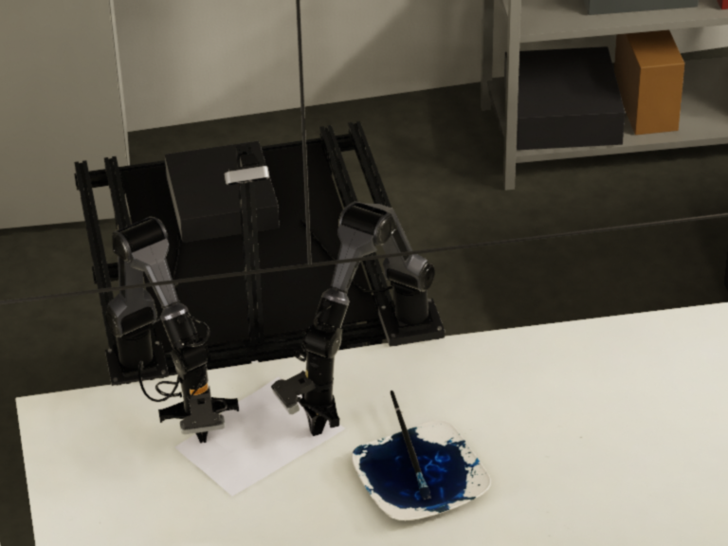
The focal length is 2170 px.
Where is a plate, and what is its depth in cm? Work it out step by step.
Pixel: (461, 475)
Edge pixels: (367, 490), (474, 453)
Apparent size = √((474 − 367)² + (490 − 453)²) = 113 px
Physical size ≈ 24.1 cm
Distance from the camera = focal length × physical size ÷ apparent size = 2170 × 24.1 ÷ 113 = 462.8 cm
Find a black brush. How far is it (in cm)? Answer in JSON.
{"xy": [410, 449], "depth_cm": 443.0}
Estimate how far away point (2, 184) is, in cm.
608.0
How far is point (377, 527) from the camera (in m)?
4.308
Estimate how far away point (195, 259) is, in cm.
499.2
